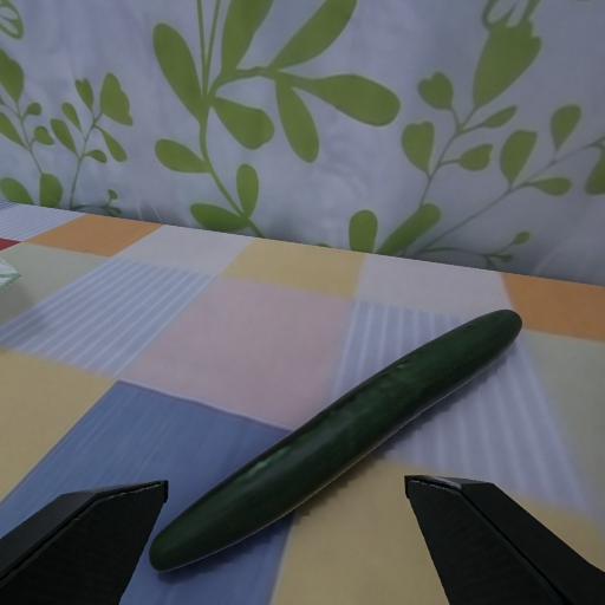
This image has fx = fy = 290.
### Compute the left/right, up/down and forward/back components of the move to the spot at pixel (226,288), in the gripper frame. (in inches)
Go 2.9 inches to the left, 3.3 inches up and 8.2 inches forward.

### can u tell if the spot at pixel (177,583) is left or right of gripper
Easy: left.

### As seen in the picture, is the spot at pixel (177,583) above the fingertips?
No.

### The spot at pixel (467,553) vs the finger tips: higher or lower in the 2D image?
In the 2D image, the spot at pixel (467,553) appears lower than the finger tips.

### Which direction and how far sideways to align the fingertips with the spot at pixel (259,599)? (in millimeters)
Should be 14 millimeters to the left.

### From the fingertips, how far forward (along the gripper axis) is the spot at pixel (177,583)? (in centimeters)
About 4.7 centimeters, forward only.

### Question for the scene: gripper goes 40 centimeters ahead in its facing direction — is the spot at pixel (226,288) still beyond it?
No.

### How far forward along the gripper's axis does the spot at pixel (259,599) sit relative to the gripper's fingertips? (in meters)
0.043 meters along the approach axis.

